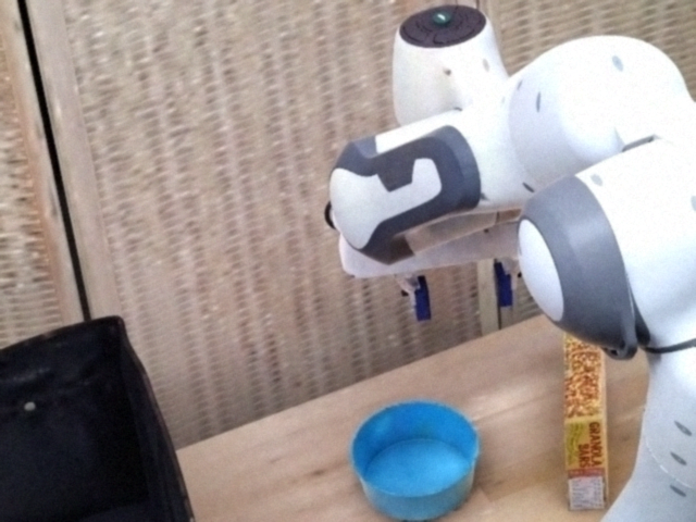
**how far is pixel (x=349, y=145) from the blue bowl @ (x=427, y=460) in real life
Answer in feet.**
1.7

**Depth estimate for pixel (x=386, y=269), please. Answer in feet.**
7.3

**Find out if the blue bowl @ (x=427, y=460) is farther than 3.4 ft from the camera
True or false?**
True.

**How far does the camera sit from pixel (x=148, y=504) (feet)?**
8.1

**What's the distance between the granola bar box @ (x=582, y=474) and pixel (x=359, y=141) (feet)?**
1.6

